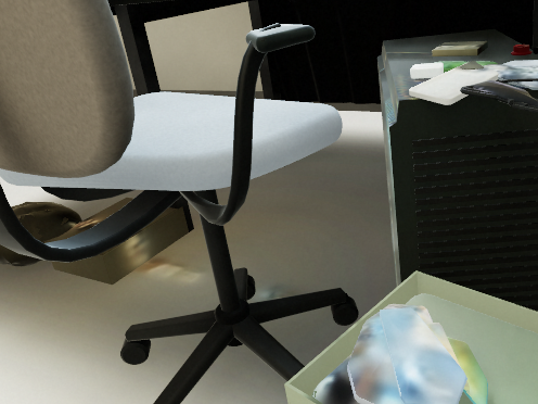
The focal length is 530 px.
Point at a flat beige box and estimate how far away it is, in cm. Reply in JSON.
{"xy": [470, 49], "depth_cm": 92.7}
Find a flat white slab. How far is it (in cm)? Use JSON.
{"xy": [449, 81], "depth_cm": 72.9}
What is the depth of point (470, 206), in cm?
76.6
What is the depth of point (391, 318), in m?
0.612
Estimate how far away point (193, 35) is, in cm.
322.5
